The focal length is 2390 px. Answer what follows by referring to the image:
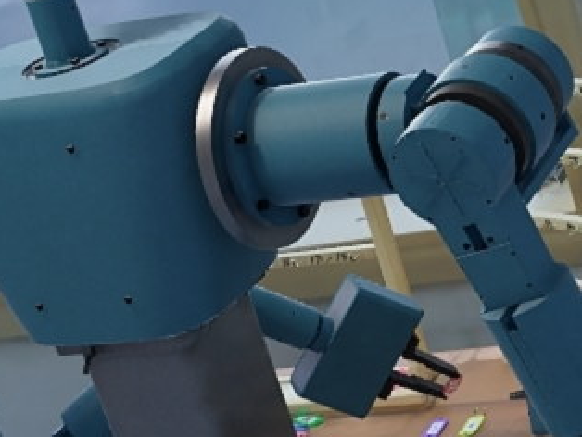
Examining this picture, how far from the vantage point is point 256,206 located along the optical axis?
6.670 feet

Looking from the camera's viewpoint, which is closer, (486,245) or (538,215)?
(486,245)

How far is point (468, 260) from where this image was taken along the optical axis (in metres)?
1.919

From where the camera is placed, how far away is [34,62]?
2167mm

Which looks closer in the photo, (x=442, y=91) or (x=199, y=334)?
(x=442, y=91)

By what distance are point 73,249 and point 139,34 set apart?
0.668 ft

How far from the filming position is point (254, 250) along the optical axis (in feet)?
7.047

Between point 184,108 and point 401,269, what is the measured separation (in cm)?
88.8

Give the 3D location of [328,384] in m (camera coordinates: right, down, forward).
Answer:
(0.041, 0.180, 2.599)

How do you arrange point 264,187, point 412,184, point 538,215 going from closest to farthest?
1. point 412,184
2. point 264,187
3. point 538,215

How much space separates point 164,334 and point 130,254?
8.1cm

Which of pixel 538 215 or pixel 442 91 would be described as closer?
pixel 442 91

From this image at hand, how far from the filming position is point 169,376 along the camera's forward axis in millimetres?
2163

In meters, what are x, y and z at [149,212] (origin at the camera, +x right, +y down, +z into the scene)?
(-0.121, -0.005, 2.048)

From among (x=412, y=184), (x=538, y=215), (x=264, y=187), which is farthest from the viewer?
(x=538, y=215)

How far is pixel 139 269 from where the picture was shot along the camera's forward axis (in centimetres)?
207.7

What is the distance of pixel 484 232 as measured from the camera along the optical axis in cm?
189.8

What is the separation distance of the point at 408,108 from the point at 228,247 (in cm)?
24.2

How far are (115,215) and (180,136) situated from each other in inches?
3.67

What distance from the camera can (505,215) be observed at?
1.892 meters

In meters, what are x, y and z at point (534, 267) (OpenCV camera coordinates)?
(0.195, 0.039, 1.911)

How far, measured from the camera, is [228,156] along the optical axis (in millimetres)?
2014

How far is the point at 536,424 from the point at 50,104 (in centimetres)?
69.9
